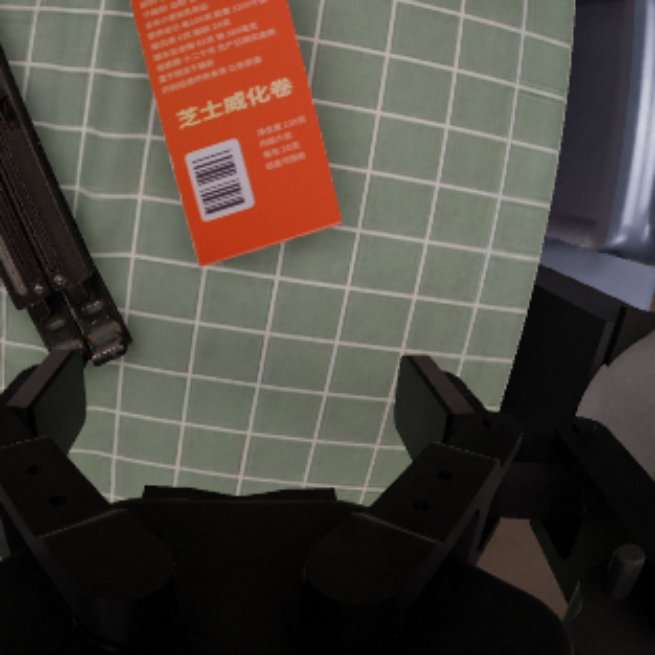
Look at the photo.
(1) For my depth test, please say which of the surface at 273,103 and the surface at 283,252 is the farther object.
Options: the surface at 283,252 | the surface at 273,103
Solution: the surface at 283,252
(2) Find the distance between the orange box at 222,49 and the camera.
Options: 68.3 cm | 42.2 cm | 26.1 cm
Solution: 26.1 cm
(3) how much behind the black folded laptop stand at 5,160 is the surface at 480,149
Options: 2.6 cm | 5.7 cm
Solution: 5.7 cm
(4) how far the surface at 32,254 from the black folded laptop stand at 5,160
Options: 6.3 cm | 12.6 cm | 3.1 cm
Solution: 6.3 cm
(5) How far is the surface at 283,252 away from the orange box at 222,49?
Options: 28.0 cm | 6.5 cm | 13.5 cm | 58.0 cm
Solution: 13.5 cm
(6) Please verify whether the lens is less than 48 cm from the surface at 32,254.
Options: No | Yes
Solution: Yes
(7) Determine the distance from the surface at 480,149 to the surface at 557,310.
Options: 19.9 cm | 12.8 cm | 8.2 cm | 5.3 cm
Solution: 19.9 cm
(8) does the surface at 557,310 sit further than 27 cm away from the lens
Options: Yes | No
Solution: Yes
